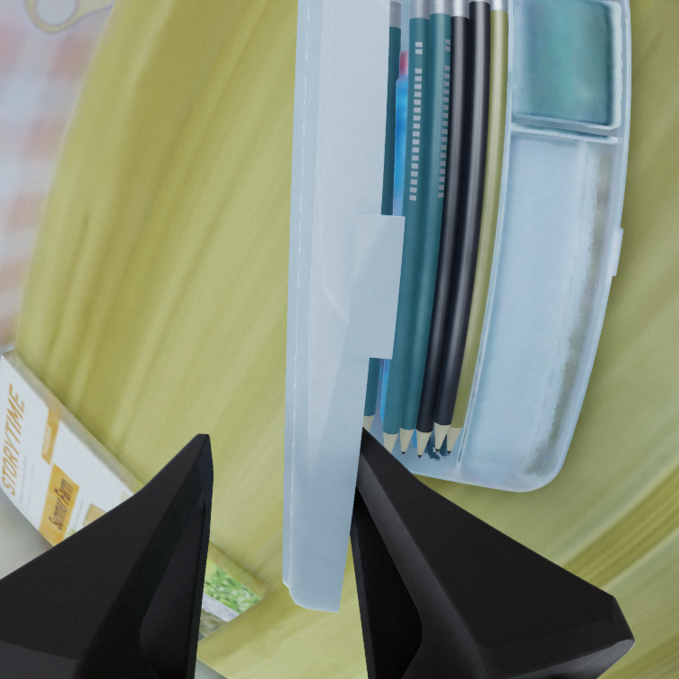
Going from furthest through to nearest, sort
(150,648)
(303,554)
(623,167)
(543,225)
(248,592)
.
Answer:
(248,592), (543,225), (623,167), (303,554), (150,648)

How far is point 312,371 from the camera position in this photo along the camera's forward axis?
8.9cm

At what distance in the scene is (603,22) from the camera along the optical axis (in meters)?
0.115

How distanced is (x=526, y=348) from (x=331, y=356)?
0.117 metres

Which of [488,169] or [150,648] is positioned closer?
[150,648]

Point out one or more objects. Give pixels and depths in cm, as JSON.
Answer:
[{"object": "teal eraser", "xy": [571, 43], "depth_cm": 12.2}, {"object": "teal pencil", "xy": [396, 402], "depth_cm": 18.3}, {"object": "black pencil", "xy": [476, 176], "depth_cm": 14.7}, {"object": "picture book", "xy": [37, 462], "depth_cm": 30.7}, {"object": "yellow pencil", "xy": [497, 8], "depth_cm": 12.6}]

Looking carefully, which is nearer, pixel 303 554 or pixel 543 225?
pixel 303 554

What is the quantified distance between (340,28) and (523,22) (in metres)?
0.099

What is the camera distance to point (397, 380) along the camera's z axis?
0.588ft

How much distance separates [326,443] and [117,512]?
43 millimetres

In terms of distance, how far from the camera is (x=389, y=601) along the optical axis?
89 mm

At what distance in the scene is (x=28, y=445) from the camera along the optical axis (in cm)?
30.4

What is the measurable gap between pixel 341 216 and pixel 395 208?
93mm

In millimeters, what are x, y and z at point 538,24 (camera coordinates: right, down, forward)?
(68, -100, 123)

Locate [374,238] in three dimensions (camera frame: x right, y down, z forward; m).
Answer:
(0.006, -0.017, 0.077)

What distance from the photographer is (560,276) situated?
6.46 inches

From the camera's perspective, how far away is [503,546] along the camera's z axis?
0.058 m

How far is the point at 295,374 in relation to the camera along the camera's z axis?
93 mm
